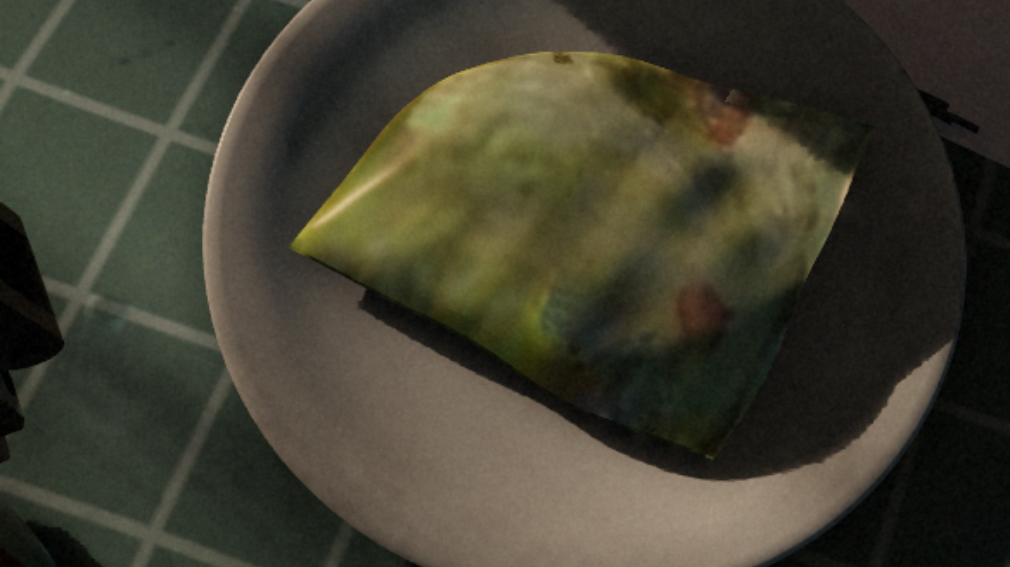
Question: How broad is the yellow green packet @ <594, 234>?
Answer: 0.107 m

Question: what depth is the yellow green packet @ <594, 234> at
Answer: 0.309 m

